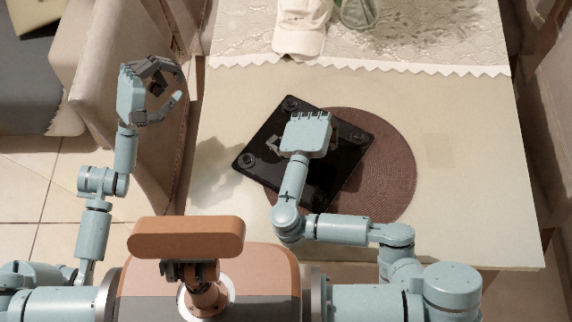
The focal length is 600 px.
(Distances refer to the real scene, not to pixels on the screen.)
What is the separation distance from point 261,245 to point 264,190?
512 millimetres

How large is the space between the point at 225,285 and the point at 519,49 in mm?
1714

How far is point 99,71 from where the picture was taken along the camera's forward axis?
1.472m

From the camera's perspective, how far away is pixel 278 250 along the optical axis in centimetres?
95.9

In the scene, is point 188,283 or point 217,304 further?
point 217,304

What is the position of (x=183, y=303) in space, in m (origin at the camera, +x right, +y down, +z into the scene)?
(-0.159, 0.221, 0.928)

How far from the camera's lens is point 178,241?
78.8cm

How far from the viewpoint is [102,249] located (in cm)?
132.4

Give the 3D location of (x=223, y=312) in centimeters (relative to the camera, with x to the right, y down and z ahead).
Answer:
(-9.5, 23.2, 91.7)

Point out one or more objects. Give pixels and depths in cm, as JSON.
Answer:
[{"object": "round brown placemat", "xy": [383, 198], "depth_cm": 144.2}]

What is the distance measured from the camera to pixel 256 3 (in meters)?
1.822

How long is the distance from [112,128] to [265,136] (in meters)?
0.392

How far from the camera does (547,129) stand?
5.861 ft

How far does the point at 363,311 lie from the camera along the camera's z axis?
3.115 feet

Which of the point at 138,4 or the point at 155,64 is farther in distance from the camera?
the point at 138,4

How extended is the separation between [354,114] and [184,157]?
2.135 ft

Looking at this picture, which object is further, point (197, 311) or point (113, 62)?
point (113, 62)

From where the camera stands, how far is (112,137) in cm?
155.7
